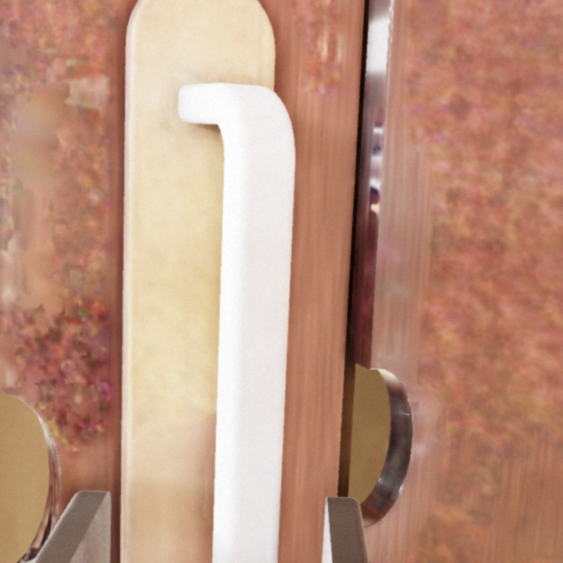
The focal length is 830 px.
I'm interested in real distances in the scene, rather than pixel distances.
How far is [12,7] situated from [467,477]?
0.150 meters

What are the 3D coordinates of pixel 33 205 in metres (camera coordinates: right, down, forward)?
(-0.046, -0.014, 0.156)

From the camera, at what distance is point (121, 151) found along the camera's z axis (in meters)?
0.161

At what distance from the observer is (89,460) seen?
0.170m

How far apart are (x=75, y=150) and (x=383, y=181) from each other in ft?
0.216

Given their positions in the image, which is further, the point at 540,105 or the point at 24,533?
the point at 24,533

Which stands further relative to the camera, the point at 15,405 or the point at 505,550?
the point at 15,405

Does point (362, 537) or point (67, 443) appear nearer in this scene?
point (362, 537)

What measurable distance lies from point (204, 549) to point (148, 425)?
3.2 cm

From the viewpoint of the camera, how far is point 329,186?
0.602 feet

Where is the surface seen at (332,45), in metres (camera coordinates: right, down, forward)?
(0.011, -0.051, 0.178)

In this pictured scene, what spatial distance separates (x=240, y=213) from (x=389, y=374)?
7.5 centimetres

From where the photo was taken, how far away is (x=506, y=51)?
0.191 m

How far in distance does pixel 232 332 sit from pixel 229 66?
0.055 metres

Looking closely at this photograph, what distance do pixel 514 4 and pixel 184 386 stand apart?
0.115m

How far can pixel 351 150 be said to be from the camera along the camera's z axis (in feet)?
0.605

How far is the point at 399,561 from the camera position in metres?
0.204

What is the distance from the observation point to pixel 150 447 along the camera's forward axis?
0.559 feet

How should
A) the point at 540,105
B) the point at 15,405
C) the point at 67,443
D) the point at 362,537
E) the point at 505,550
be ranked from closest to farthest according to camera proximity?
the point at 362,537
the point at 67,443
the point at 540,105
the point at 505,550
the point at 15,405

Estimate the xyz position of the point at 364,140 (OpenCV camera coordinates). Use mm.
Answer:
(19, -32, 187)

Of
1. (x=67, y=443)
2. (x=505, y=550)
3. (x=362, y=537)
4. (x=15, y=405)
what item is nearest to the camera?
(x=362, y=537)

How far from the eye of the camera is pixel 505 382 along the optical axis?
21.0cm

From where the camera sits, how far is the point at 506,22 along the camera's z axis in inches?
7.48
